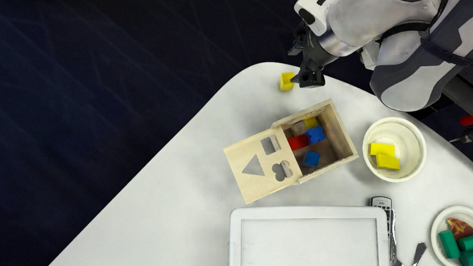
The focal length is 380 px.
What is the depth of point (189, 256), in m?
0.87
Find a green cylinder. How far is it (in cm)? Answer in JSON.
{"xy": [469, 241], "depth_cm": 87.6}
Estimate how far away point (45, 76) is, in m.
1.67
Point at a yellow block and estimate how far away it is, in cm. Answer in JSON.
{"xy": [388, 163], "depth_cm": 91.1}
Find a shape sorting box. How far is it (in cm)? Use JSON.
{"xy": [338, 151], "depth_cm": 89.2}
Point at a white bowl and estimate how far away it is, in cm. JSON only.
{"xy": [405, 135], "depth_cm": 92.9}
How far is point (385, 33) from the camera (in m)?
0.57
